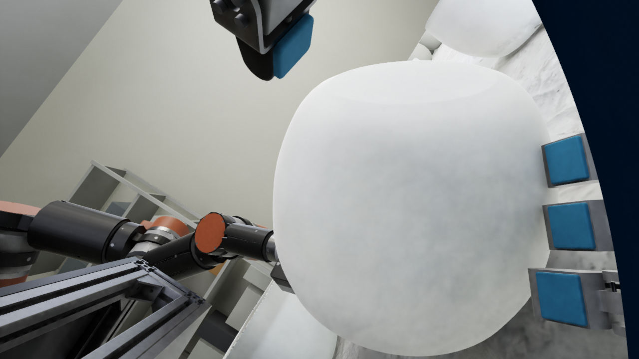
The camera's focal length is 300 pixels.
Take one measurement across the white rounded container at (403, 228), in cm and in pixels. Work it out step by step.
Actual size ≈ 21.2 cm
Edge pixels: (415, 60), (415, 356)
Apparent size = 356 − 60 = 296 px
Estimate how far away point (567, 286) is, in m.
0.14
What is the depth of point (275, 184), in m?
0.24
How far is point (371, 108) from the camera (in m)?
0.17
